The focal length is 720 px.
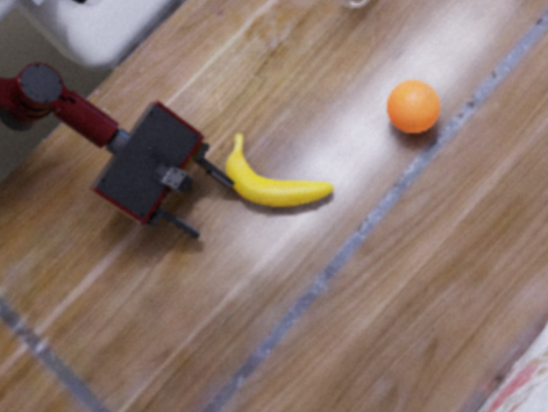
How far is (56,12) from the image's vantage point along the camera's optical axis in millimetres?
1322

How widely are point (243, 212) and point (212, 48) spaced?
0.911 feet

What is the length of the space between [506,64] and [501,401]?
51.6 centimetres

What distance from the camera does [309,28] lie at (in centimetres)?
111.9

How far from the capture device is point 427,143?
1.038 metres

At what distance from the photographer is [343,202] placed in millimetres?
1031

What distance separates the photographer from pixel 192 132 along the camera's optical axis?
99.5 cm

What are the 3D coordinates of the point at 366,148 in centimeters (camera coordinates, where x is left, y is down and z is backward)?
(-13.7, -8.5, -104.9)

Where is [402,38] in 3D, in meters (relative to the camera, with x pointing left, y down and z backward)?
(-0.198, -0.258, -1.092)

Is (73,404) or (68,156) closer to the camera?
(73,404)

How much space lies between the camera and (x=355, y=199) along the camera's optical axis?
40.54 inches

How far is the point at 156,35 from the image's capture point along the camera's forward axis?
1.155m

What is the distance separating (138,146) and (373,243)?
1.150ft

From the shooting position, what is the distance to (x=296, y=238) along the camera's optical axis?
3.366 ft

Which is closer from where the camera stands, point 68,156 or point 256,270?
point 256,270

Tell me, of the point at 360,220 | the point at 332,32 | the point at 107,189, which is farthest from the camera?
the point at 332,32

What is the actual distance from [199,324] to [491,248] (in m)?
0.421

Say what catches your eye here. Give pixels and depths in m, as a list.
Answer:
- banana [268,191]: 1.013 m
- orange sphere [415,117]: 0.985 m
